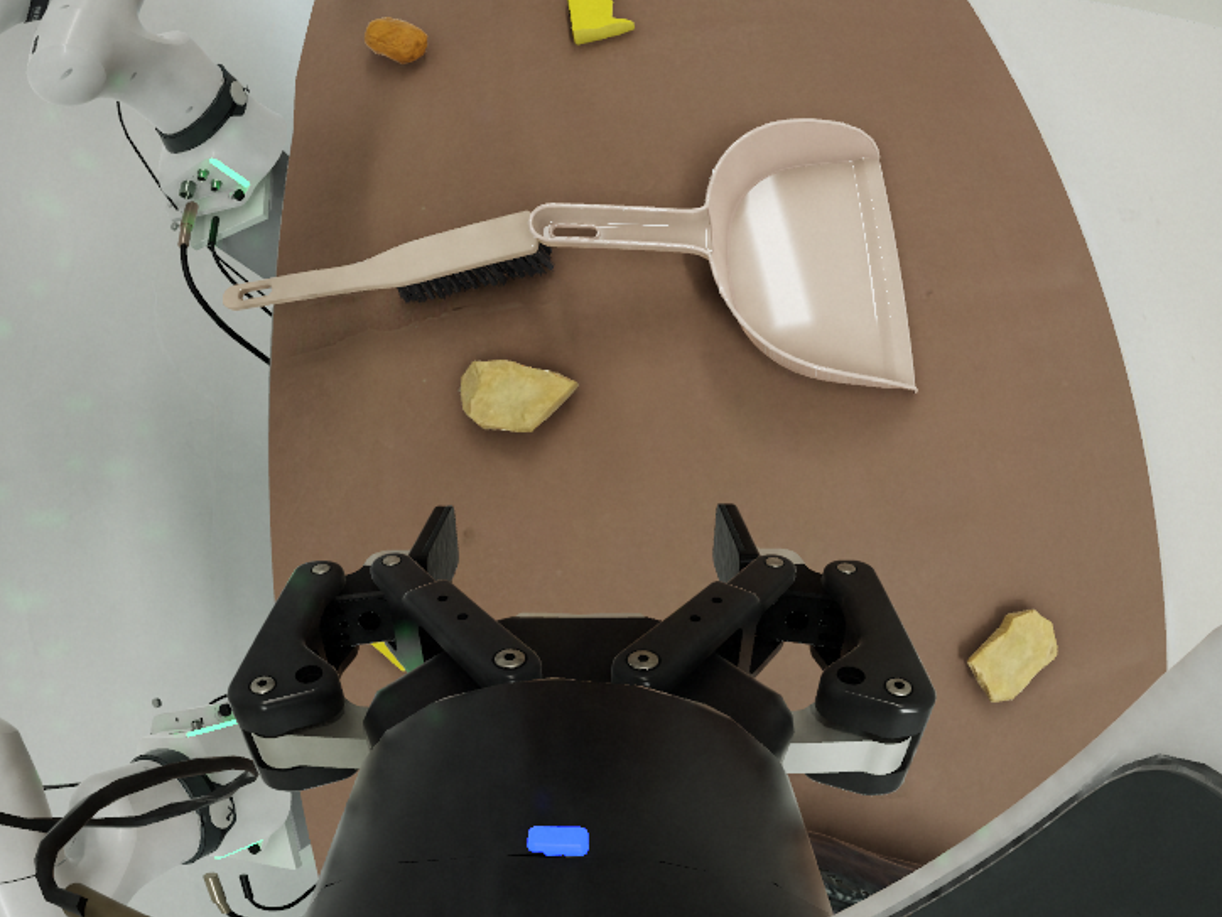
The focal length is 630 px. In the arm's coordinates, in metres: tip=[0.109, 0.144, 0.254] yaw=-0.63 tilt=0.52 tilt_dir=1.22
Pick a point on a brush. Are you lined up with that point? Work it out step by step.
Brush: at (461, 255)
Where the gripper would land: (644, 533)
Offset right in the picture ≈ -0.136 m
Offset up in the picture ≈ 0.212 m
Picture right, in the arm's axes = (cos(yaw), sin(yaw)) = (cos(-0.63), sin(-0.63)) = (0.808, -0.589)
Picture up, in the arm's axes = (-sin(yaw), cos(yaw)) = (0.589, 0.808)
Move = offset right × picture right + offset up × picture up = -0.136 × (0.808, -0.589) + 0.212 × (0.589, 0.808) = (0.015, 0.251) m
Goal = tip + move = (0.109, 0.144) + (0.015, 0.251) = (0.124, 0.395) m
Length of the move = √(0.015² + 0.251²) = 0.251 m
Lined up (within 0.02 m)? 0.251 ≥ 0.02, so no
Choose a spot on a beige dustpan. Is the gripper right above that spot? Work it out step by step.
Beige dustpan: at (809, 189)
Where the gripper would land: (644, 533)
Offset right in the picture ≈ 0.148 m
Offset up in the picture ≈ 0.284 m
Picture right, in the arm's axes = (cos(yaw), sin(yaw)) = (cos(-0.63), sin(-0.63)) = (0.808, -0.589)
Picture up, in the arm's axes = (-sin(yaw), cos(yaw)) = (0.589, 0.808)
Move = offset right × picture right + offset up × picture up = 0.148 × (0.808, -0.589) + 0.284 × (0.589, 0.808) = (0.287, 0.142) m
Goal = tip + move = (0.109, 0.144) + (0.287, 0.142) = (0.396, 0.286) m
Length of the move = √(0.287² + 0.142²) = 0.320 m
Lined up (within 0.02 m)? 0.320 ≥ 0.02, so no
